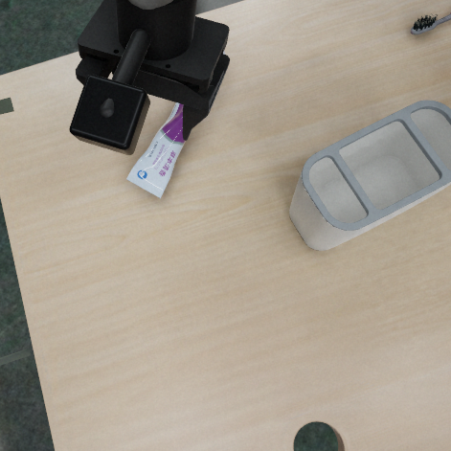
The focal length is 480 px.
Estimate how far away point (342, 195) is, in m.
0.532
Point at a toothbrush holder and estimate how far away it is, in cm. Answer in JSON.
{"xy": [380, 160], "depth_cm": 54.0}
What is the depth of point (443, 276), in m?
0.503
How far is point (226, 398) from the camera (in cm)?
48.4
